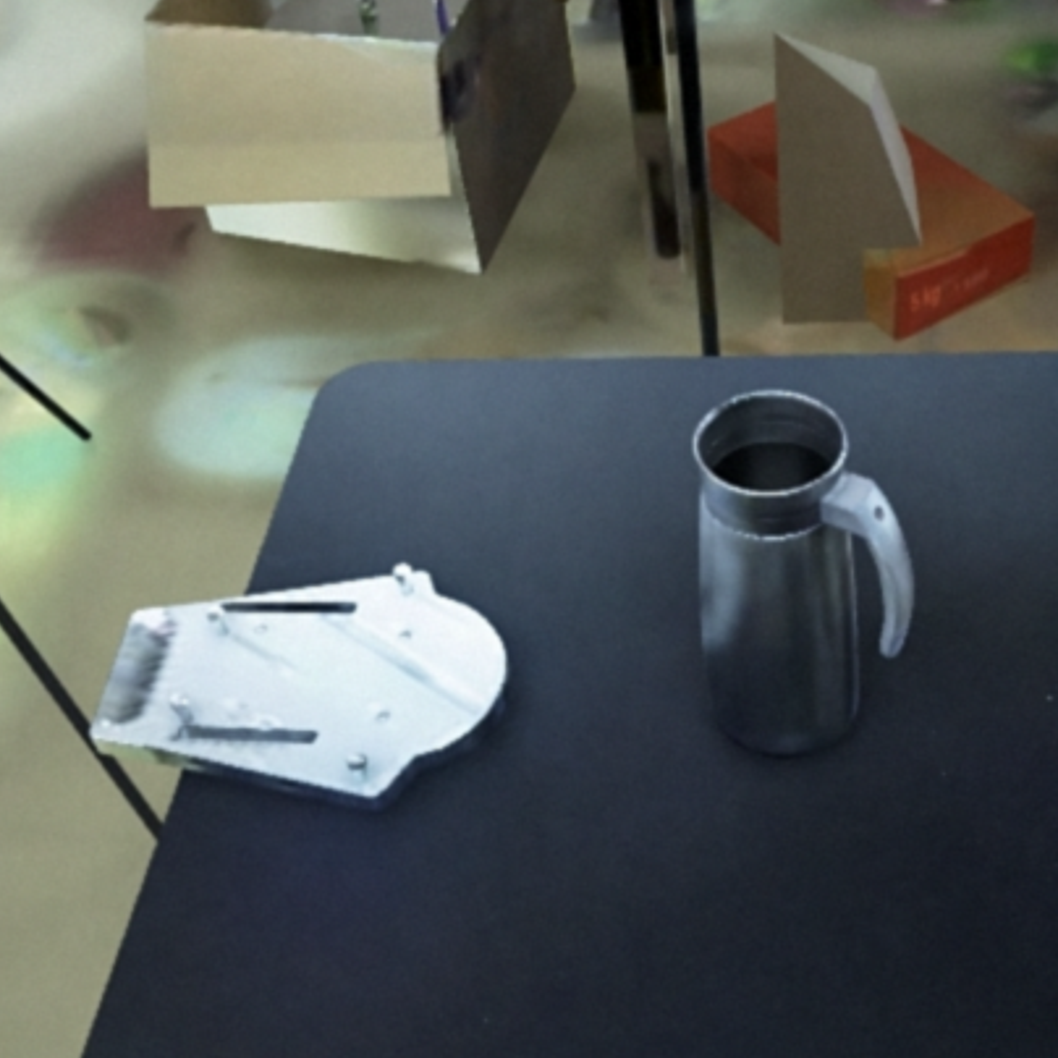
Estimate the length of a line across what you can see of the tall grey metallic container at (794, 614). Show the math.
Real size ≈ 12.2 cm
Opposite edges: (699, 577), (910, 570)
Size in pixels = √((910 - 699)² + (577 - 570)²) = 211 px
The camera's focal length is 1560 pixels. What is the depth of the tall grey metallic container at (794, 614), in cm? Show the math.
Distance from the camera = focal length × real size / size in pixels = 1560 × 12.2 / 211 = 90.2 cm
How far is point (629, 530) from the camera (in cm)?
113.8
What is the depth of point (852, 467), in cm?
115.2
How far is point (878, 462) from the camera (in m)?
1.152
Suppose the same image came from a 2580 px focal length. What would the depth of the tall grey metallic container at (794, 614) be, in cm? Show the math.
Distance from the camera = focal length × real size / size in pixels = 2580 × 12.2 / 211 = 149.2 cm
